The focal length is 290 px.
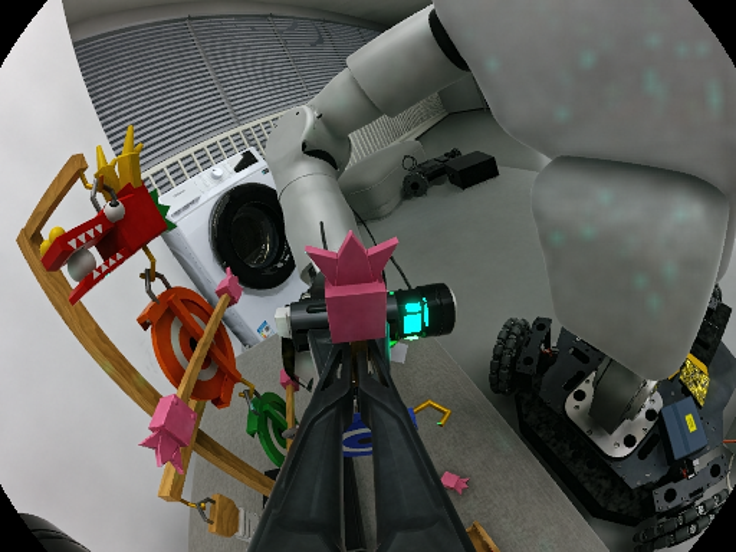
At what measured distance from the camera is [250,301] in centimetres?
115.6

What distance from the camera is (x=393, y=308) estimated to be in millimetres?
199

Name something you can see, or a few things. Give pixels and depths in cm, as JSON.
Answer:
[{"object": "stand", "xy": [78, 327], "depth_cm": 11.6}]

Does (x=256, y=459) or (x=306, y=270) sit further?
(x=256, y=459)

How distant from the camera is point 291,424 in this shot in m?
0.18

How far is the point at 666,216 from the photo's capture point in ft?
0.32

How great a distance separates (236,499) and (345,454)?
0.34 m

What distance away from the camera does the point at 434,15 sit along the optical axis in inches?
7.30

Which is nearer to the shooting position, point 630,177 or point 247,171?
point 630,177

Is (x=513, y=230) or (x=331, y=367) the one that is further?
(x=513, y=230)

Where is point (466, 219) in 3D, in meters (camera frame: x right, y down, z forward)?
(0.544, -0.314, 1.529)

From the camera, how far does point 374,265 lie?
0.229 feet

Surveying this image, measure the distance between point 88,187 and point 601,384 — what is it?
23.62 inches

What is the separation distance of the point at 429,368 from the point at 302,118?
1.239 ft

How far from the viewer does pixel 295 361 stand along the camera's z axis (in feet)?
0.72

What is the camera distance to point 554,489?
0.708 ft

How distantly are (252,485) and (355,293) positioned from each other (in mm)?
256

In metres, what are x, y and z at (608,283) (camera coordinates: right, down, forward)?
(0.177, 0.006, 0.163)
